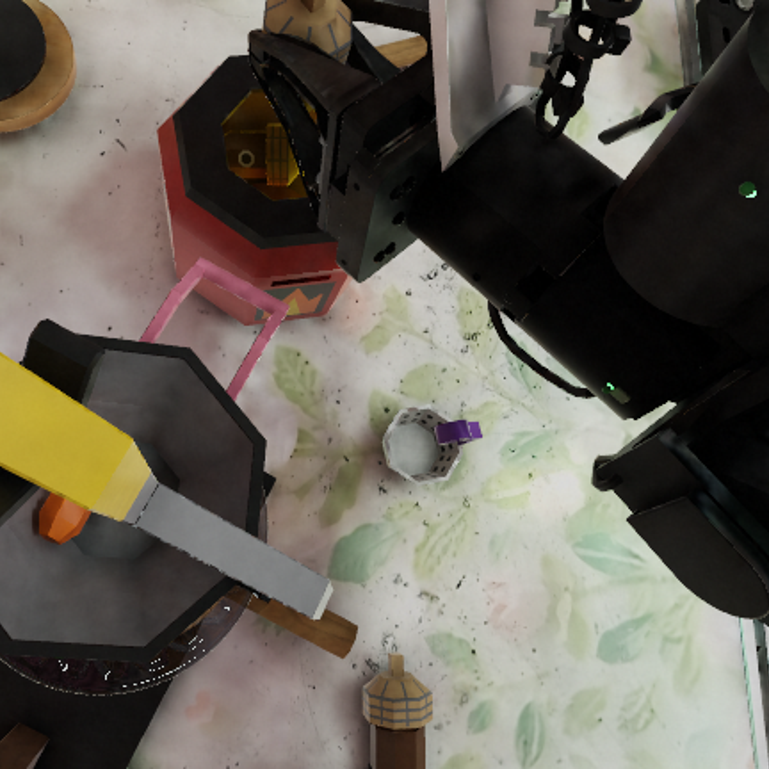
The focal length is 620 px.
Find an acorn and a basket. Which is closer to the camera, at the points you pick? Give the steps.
Acorn: pixel (406, 693), depth ≈ 33.2 cm
Basket: pixel (433, 435), depth ≈ 40.2 cm
Compare the depths: 33.2 < 40.2
Closer: acorn
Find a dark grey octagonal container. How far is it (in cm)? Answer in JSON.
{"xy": [198, 493], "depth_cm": 19.3}
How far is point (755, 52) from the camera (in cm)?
12.5
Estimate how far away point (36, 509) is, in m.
0.188
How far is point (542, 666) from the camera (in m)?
0.380
